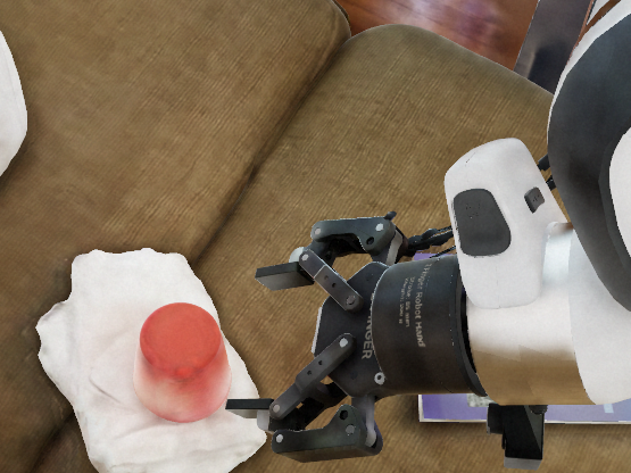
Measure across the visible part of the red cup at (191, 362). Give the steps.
True size ≈ 6.8 cm
Edge pixels: (134, 362), (228, 362)
Apparent size = 228 - 134 = 94 px
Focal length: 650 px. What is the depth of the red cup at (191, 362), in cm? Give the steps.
Distance from the camera = focal length × true size / apparent size = 650 × 6.8 / 94 = 47.0 cm
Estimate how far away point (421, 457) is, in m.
0.55
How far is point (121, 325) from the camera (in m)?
0.53
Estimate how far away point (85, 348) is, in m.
0.52
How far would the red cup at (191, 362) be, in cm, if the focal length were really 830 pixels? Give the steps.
Distance from the camera = focal length × true size / apparent size = 830 × 6.8 / 94 = 60.0 cm
